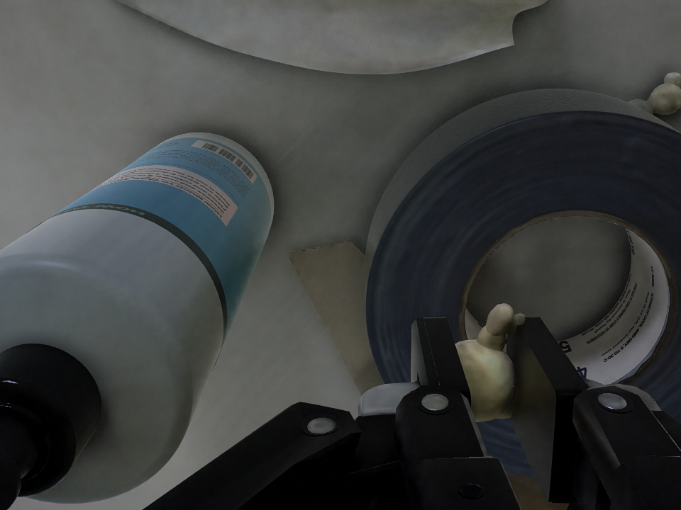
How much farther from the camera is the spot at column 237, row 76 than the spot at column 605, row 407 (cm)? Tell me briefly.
Close to 20.0 cm.
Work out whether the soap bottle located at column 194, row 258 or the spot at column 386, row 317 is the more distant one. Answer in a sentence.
I'd go with the spot at column 386, row 317.
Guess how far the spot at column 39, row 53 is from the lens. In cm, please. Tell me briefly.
32.0 cm.
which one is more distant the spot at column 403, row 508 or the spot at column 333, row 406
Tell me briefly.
The spot at column 333, row 406, I'd say.
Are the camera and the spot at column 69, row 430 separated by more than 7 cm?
yes
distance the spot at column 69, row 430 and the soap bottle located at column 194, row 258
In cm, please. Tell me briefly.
~6.3 cm
